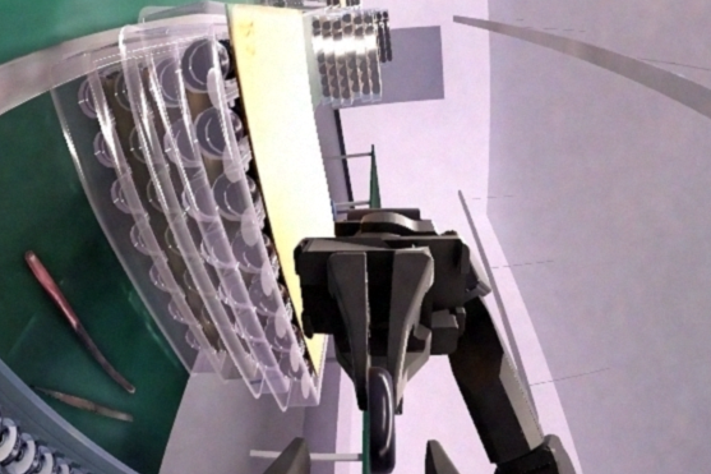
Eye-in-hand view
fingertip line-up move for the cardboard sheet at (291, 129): 9.9 cm left, then 8.4 cm up
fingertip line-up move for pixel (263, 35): 10.6 cm left, then 17.7 cm up
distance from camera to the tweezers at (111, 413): 26.6 cm
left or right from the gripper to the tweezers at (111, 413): Left
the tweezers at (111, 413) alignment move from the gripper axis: 26.6 cm left, then 15.4 cm down
